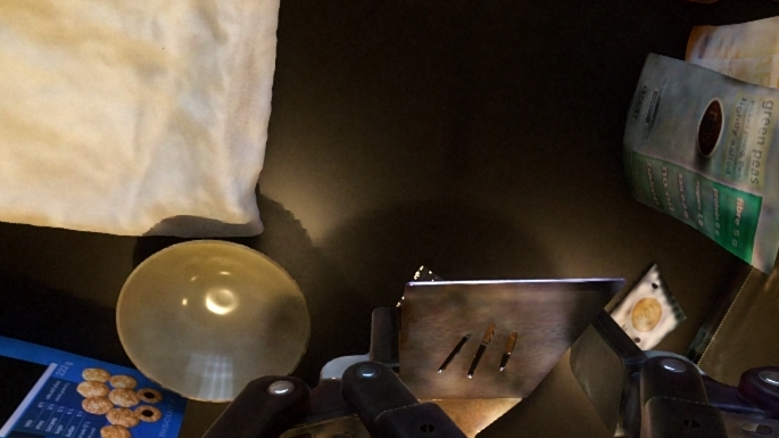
Operator: how to center the jaws on the bowl @ x=212, y=332? left or right, up or down, how much
Tell me briefly.
Robot: About 19.9 cm left and 17.0 cm down.
Operator: Check whether the green grey pouch @ x=731, y=187 lies right of the TCP. Write 1 for yes and 0 for no.
Robot: 1
Operator: Distance from the jaw tips to the green grey pouch @ x=731, y=187 along the approach axis? Tell me briefly.
Robot: Estimated 24.3 cm.
